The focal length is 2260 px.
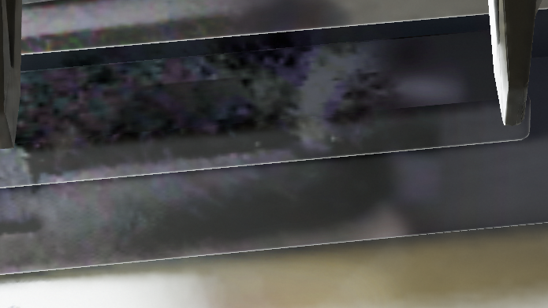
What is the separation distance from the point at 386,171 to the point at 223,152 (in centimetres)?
6.0

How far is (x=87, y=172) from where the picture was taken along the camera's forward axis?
797mm

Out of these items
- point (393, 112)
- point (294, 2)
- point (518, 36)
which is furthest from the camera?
point (393, 112)

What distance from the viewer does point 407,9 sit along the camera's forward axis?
744 millimetres

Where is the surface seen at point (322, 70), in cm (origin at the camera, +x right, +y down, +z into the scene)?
(1.7, -3.0, 82.0)

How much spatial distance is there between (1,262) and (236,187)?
3.53 inches

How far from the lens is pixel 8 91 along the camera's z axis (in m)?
0.41

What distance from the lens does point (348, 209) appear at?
820 mm

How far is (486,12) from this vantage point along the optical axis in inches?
29.46

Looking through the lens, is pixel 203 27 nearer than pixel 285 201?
Yes

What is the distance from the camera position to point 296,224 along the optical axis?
822mm

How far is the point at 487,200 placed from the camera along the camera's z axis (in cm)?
82.4

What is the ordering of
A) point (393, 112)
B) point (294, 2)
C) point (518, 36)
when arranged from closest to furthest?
point (518, 36), point (294, 2), point (393, 112)

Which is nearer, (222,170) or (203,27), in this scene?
(203,27)

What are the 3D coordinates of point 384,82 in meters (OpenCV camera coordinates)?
(0.040, -0.026, 0.812)

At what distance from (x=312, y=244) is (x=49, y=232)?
96 millimetres

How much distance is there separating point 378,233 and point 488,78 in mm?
71

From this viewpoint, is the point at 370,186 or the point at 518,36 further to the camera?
the point at 370,186

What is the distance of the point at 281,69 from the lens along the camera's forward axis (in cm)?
82.1

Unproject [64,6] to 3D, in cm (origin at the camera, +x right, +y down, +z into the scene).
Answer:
(-6.8, -4.8, 73.1)

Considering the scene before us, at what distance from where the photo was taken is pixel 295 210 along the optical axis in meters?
0.82

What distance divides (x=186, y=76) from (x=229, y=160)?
0.04m

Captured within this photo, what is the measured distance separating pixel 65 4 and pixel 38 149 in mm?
77
